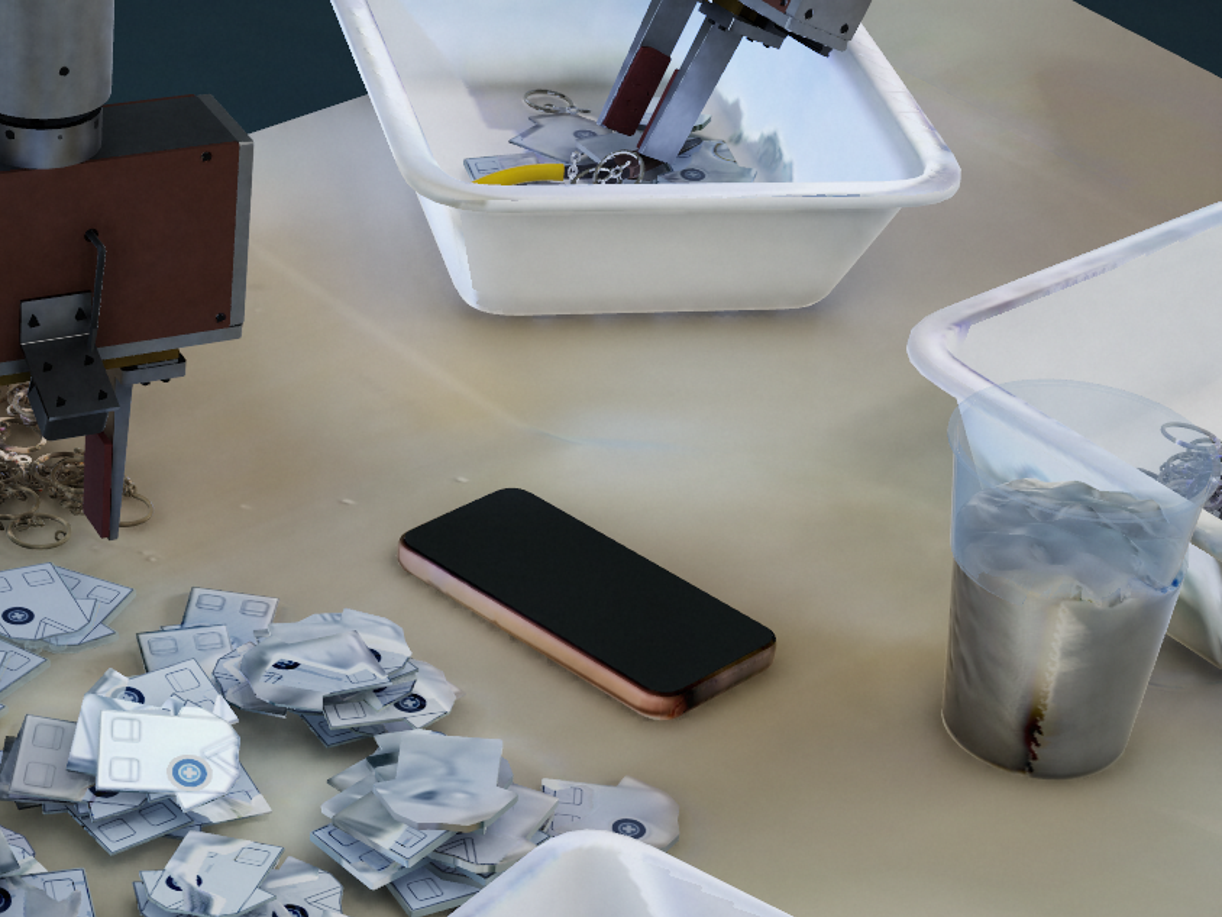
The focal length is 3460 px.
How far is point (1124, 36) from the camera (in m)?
1.921
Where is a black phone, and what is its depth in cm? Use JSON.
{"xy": [561, 562], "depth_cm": 137.6}
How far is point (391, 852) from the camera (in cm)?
117.4
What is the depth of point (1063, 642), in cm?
125.8
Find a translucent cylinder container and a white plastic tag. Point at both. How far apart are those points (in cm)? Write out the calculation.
Translucent cylinder container: pixel (1082, 457), depth ≈ 131.5 cm
White plastic tag: pixel (26, 620), depth ≈ 131.9 cm
Difference across the image ≈ 40.7 cm
Depth difference = 131.9 - 131.5 = 0.4 cm
Total distance = sqrt(difference across the image^2 + depth difference^2) = sqrt(40.7^2 + 0.4^2) = 40.7 cm
